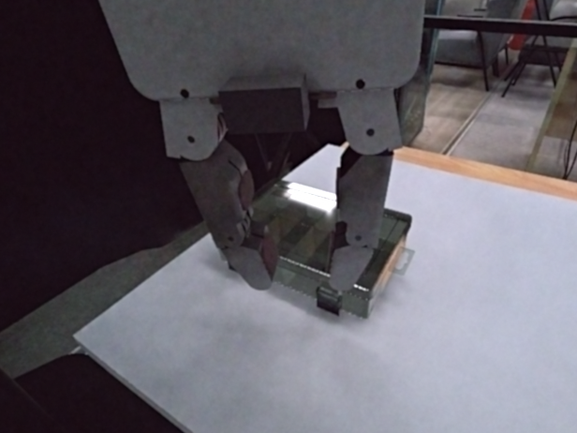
The actual distance between the surface at (x=487, y=22) and the surface at (x=549, y=360) is close to 1063 mm.
Relative to the camera, the surface at (x=559, y=401) sits at a depth of 260 mm.
The range from the camera to the surface at (x=410, y=201) is 496 mm.
Measured point to point, the surface at (x=559, y=401) and the surface at (x=468, y=362) are 69 mm apart.
The surface at (x=397, y=280) lies at a distance from the surface at (x=410, y=201) of about 162 mm.
In this photo, of the surface at (x=397, y=280) and the surface at (x=468, y=362), the more distant one is the surface at (x=397, y=280).
Checking the surface at (x=324, y=144) against the surface at (x=487, y=22), the farther from the camera turns out to be the surface at (x=324, y=144).
The image puts the surface at (x=549, y=360) at a depth of 287 mm.
